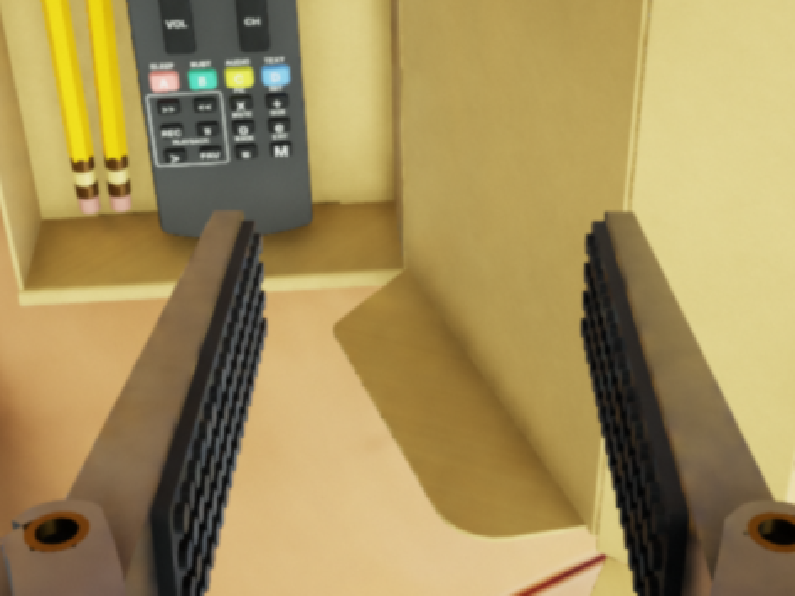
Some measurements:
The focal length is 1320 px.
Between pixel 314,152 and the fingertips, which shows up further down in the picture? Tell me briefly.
In the picture, the fingertips appear further down.
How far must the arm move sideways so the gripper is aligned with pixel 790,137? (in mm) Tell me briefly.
It's 65 mm right.
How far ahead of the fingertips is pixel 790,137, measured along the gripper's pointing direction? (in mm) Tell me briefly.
38 mm from the fingertips.
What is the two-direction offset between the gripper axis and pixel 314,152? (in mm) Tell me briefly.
Shift 37 mm left and 66 mm down.
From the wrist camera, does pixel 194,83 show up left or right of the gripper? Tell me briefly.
Confirmed: left.
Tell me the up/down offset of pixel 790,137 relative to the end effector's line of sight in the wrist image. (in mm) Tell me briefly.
Offset is 8 mm up.
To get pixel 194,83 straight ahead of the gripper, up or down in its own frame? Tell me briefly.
It's down.
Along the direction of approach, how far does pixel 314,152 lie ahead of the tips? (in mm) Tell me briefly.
Still 219 mm.
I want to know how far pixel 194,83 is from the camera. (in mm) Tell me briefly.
It's roughly 390 mm from the lens.
